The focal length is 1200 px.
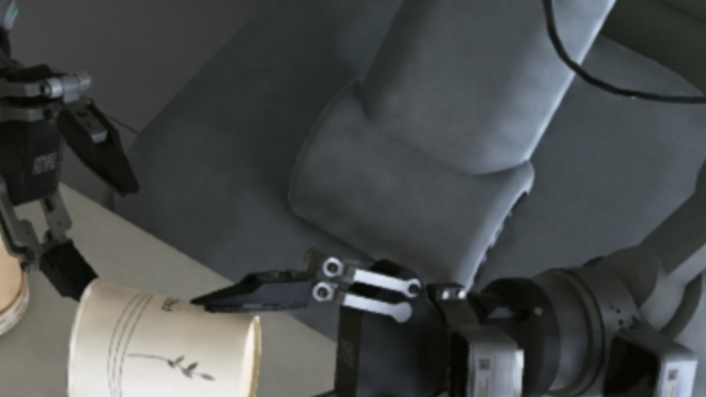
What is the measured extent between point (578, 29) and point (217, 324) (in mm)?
606

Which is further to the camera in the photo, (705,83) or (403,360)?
(705,83)

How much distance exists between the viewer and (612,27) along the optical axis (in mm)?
1482

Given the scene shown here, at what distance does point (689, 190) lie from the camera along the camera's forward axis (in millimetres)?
1270

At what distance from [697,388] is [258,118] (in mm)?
641

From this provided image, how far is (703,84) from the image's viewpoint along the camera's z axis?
1.473 meters

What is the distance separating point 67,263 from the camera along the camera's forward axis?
2.168 feet

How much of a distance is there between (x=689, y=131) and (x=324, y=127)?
0.432 m

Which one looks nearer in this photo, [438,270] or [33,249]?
[33,249]

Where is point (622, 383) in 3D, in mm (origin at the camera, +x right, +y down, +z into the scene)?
(141, 97, 645)

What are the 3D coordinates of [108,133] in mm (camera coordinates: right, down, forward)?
(-124, -33, 603)

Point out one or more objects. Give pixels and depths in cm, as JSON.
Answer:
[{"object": "white cup", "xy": [192, 380], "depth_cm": 56.1}]

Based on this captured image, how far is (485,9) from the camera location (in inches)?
42.58

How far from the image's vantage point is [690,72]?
147.0 centimetres

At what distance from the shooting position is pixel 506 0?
107.6 cm

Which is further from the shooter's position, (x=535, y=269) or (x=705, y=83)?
(x=705, y=83)

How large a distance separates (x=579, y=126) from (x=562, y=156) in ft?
0.162

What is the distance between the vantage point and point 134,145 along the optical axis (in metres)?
1.228
